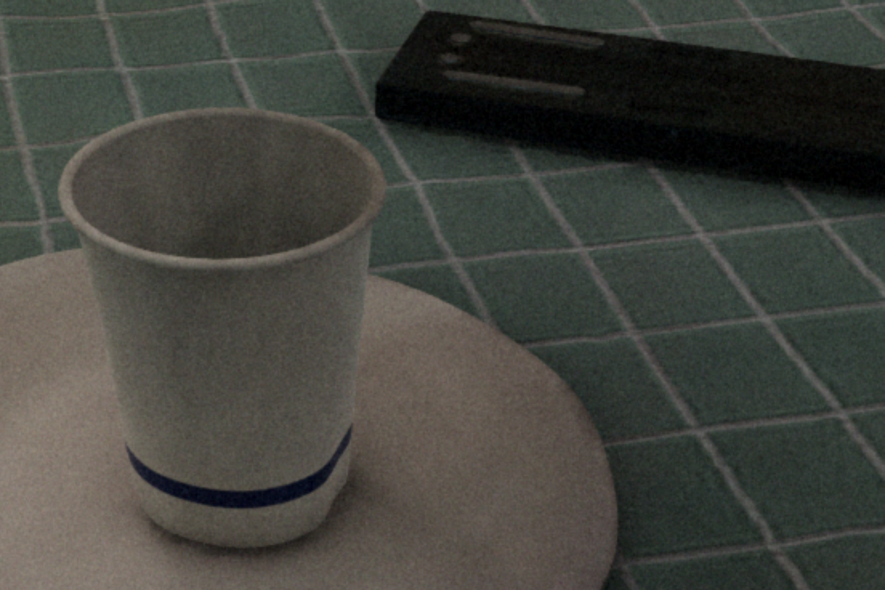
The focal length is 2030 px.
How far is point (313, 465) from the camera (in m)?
0.459
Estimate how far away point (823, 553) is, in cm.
47.5
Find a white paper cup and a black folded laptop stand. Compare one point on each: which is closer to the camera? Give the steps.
White paper cup: pixel (226, 329), depth ≈ 42.6 cm
Black folded laptop stand: pixel (839, 111), depth ≈ 63.7 cm
Compare the depths: 42.6 < 63.7
Answer: white paper cup
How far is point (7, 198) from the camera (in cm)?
61.0
